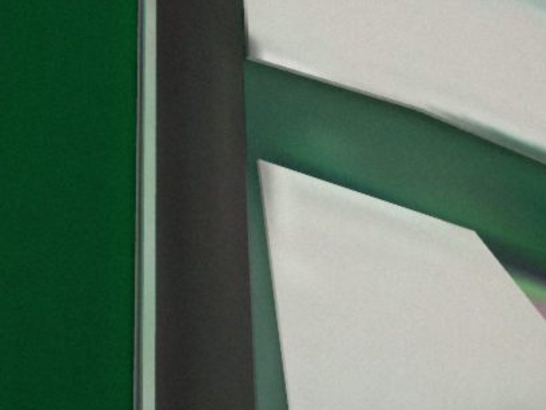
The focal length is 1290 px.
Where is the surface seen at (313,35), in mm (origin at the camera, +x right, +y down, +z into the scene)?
(16, -66, 503)

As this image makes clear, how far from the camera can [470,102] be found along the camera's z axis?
0.550 metres

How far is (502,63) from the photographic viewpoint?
581 mm

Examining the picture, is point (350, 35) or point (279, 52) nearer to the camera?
point (279, 52)

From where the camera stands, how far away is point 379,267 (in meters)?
0.467

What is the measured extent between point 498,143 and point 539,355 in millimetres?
99

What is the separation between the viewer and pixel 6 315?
35.9 centimetres

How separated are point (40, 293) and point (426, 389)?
15.2 cm

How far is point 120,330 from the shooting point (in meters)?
0.381

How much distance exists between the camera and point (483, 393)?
47.2 centimetres

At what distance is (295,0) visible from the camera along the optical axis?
50.6 cm

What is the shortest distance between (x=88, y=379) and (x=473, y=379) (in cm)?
16.5

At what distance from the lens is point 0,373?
35.0 cm

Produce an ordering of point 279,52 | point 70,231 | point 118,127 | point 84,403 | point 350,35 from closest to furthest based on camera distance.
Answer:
point 84,403
point 70,231
point 118,127
point 279,52
point 350,35

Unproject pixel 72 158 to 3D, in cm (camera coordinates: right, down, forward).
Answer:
(-6.2, -1.4, 39.9)

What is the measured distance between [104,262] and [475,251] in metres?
0.177

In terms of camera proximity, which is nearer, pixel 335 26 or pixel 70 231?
pixel 70 231

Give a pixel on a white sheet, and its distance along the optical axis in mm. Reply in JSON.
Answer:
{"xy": [489, 46], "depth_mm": 580}
